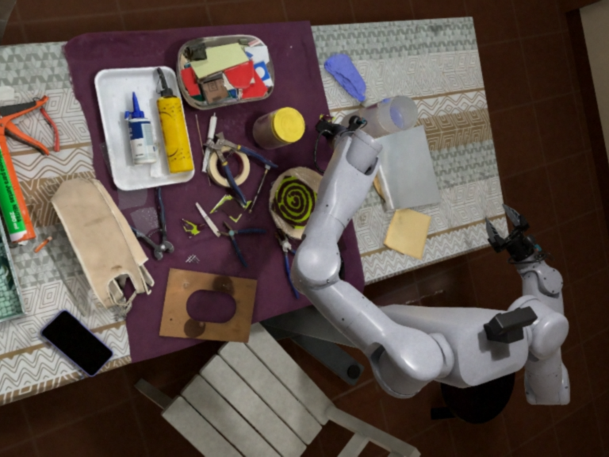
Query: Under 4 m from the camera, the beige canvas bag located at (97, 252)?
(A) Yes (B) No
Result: (A) Yes
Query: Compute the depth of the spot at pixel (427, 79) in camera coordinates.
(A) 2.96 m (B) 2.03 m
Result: (B) 2.03 m
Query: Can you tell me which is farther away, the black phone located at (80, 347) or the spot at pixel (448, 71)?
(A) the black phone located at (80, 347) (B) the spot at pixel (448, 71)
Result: (B) the spot at pixel (448, 71)
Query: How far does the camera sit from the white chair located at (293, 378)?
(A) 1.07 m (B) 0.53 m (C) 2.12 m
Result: (C) 2.12 m
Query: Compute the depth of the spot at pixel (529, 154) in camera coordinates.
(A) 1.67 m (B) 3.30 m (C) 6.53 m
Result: (B) 3.30 m
